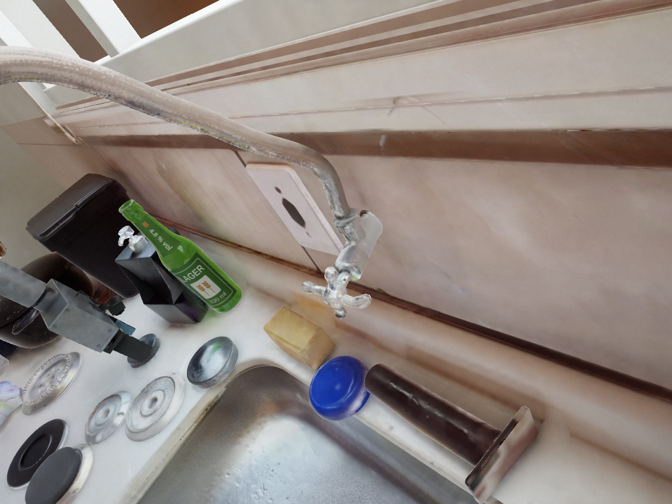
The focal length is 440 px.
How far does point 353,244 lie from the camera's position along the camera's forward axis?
0.367 metres

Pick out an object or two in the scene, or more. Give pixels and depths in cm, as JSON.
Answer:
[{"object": "blue plastic lid", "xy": [333, 384], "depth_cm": 52.0}, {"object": "metallic tap", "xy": [360, 235], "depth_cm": 36.6}, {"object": "dark brown utensil", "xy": [438, 420], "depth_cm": 40.8}, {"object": "green glass bottle", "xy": [177, 252], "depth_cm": 66.8}, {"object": "tap spout", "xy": [68, 71], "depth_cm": 20.1}]

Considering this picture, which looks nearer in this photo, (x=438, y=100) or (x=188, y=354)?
(x=438, y=100)

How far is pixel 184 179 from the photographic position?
0.663 m

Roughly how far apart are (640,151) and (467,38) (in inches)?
3.58

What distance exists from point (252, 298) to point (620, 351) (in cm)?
55.8

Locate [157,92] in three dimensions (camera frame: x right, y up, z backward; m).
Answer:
(-0.095, 0.085, -0.232)

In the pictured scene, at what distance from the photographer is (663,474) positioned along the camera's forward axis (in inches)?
13.03

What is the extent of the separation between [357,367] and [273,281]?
0.749ft

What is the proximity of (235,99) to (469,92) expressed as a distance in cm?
21.5

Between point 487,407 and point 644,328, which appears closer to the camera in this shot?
point 644,328

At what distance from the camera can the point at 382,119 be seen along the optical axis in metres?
0.267

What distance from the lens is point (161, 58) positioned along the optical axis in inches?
18.36

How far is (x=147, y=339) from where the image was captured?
30.80 inches

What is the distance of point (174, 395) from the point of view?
2.134 ft

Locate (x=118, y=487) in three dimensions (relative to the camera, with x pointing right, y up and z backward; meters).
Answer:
(-0.293, -0.317, -0.587)

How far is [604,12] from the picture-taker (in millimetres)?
156

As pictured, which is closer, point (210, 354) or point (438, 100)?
point (438, 100)
